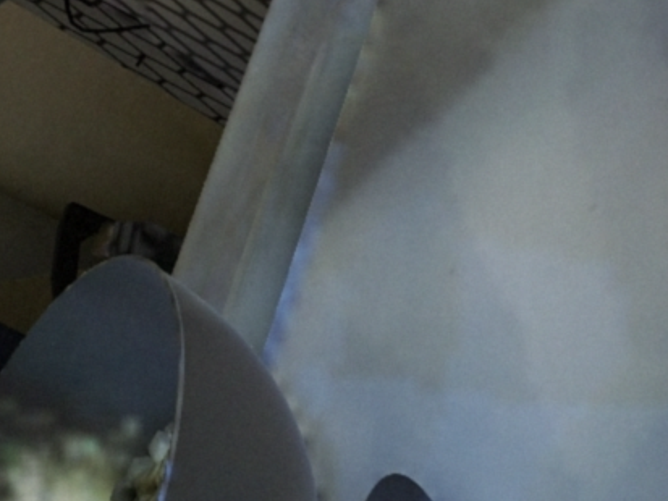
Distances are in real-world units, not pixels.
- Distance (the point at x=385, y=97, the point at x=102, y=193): 1458 millimeters
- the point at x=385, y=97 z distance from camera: 292 millimeters
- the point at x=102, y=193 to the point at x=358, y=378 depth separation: 1450 millimeters
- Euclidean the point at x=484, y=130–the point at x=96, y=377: 117 millimeters
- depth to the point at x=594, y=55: 224 millimeters
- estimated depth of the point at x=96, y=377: 256 millimeters
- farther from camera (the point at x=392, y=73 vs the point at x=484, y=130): The point at x=392, y=73
